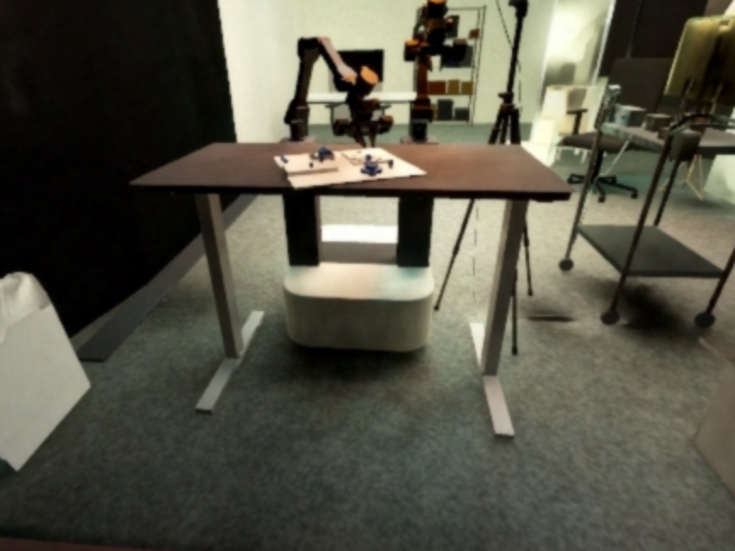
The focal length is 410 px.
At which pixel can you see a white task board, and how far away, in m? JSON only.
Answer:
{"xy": [329, 170], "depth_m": 1.175}

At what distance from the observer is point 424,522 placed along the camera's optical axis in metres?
1.175

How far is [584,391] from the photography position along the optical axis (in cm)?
162.3

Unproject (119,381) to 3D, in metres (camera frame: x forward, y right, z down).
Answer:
(1.637, -1.003, 0.429)

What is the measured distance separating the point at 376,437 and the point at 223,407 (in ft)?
1.906

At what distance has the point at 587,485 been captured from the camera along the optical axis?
1.284 m

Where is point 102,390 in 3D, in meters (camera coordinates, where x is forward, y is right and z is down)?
(1.595, -1.046, 0.452)

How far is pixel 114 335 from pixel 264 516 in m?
1.187

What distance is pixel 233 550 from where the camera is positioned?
1100 millimetres

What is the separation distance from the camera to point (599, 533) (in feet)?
3.816

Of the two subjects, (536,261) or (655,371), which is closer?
(655,371)

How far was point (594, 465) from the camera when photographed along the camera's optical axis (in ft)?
4.415

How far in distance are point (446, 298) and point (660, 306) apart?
3.493 feet

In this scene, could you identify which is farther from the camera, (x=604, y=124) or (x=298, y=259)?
(x=604, y=124)

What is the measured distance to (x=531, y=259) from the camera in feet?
8.593

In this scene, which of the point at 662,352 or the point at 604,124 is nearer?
the point at 662,352

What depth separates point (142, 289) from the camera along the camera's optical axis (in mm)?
2232

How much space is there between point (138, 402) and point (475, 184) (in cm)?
143.6
